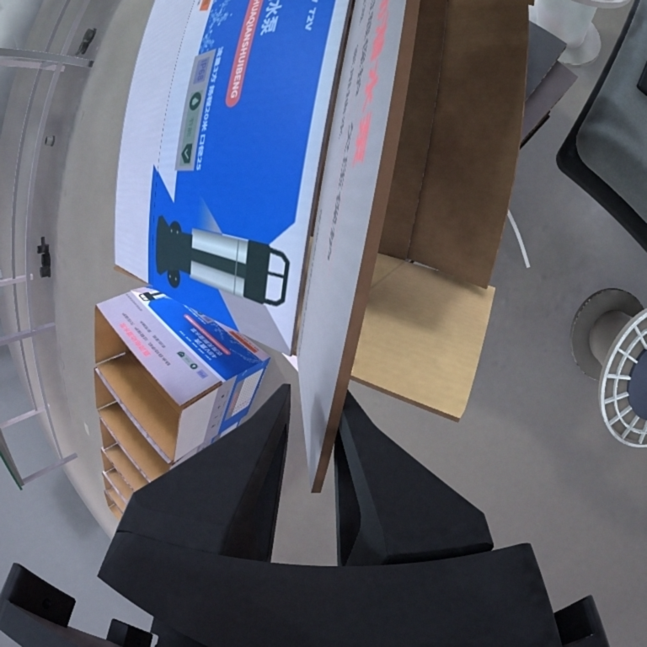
**From the jaws, how far left or right is the spot at column 313, row 114, in cm? Positive means right.**
-0.3

**What's the sideways correction so the jaws line up with the spot at column 489, row 48, in cm? Use signs: + is right.**
18.3

**What is the lateral distance, with direction, from the gripper tips to the spot at column 221, row 316, in cm? Use signs: + is right.**
-7.5

